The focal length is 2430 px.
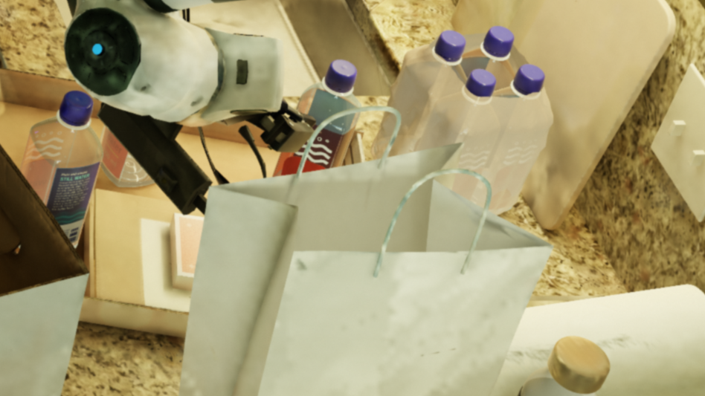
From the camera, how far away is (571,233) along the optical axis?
2644 mm

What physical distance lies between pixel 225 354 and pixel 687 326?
1.606 feet

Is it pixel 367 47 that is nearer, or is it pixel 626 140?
pixel 626 140

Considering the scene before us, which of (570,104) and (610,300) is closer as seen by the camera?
(610,300)

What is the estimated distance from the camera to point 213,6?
3.016 metres

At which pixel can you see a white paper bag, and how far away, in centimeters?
(297, 297), 192.7 centimeters

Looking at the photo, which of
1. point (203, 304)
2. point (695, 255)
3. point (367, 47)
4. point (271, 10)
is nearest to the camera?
point (203, 304)

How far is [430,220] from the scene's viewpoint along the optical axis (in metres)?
2.016

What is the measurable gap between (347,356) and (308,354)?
37 mm

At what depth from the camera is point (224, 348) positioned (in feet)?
6.763

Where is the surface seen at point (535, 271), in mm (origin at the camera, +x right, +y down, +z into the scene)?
(150, 60, 1982)

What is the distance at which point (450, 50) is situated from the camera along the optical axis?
253.2cm

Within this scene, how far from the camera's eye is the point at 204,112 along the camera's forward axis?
6.864 ft

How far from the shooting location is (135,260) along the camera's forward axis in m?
2.364

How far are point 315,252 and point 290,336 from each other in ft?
0.289

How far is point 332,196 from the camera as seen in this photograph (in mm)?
2015

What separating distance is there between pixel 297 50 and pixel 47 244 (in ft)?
3.307

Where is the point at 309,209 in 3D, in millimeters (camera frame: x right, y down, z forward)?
(-36, 9, 2016)
